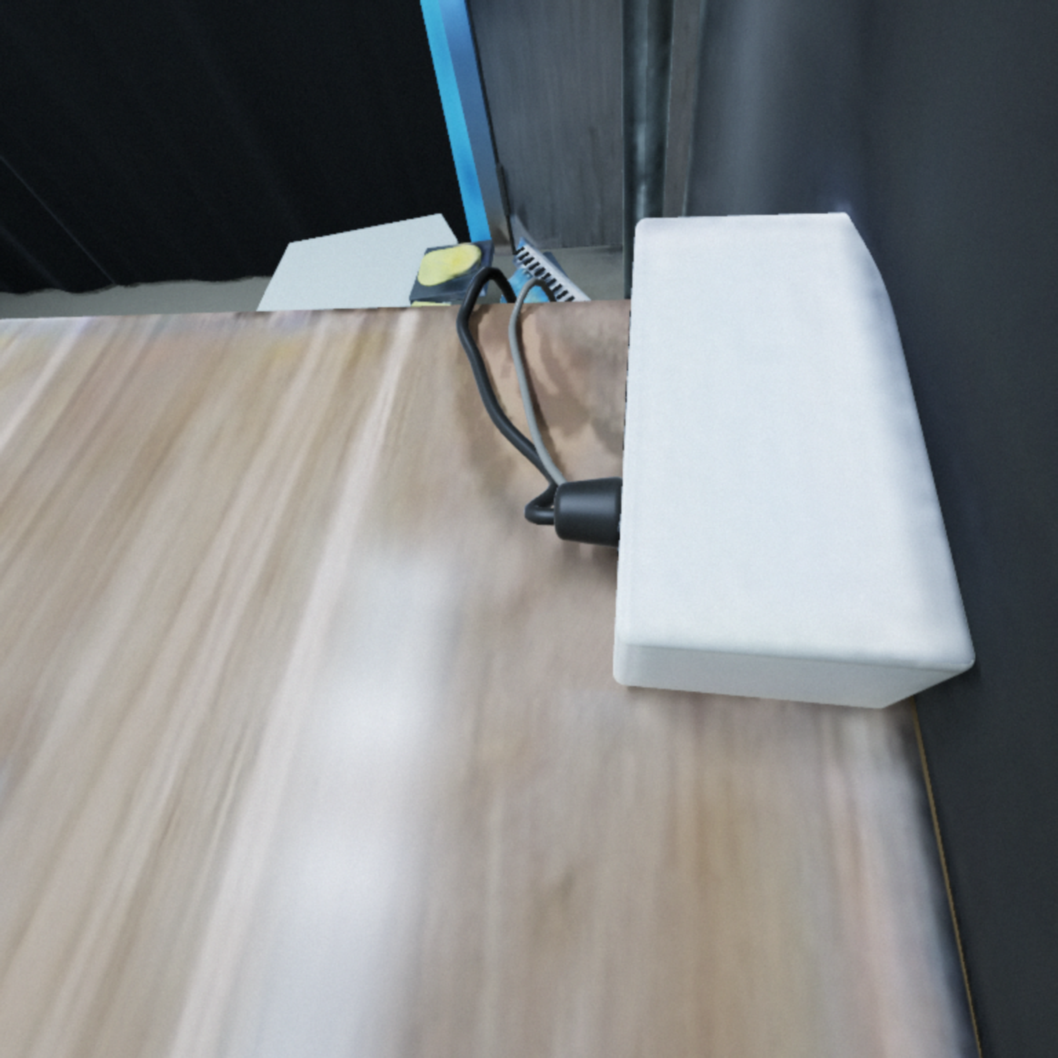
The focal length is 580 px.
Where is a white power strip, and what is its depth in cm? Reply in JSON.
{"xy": [790, 449], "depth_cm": 13.8}
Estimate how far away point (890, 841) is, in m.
0.139
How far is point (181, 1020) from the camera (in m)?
0.142
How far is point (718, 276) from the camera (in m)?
0.168
